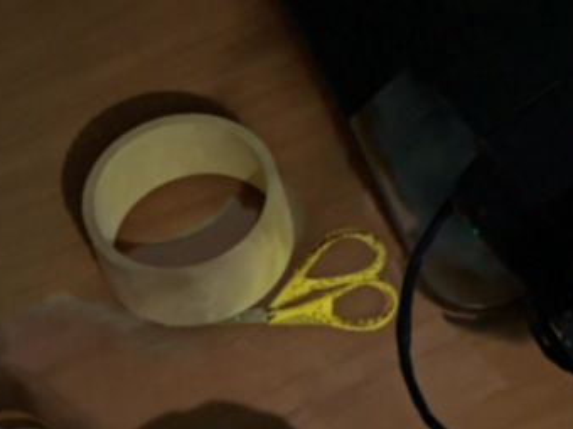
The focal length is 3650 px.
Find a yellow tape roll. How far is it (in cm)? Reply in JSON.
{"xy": [145, 290], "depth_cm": 160.8}
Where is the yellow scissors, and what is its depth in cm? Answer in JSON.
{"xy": [295, 285], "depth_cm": 163.0}
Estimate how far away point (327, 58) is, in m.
1.59
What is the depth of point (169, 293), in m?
1.60
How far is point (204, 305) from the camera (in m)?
1.61
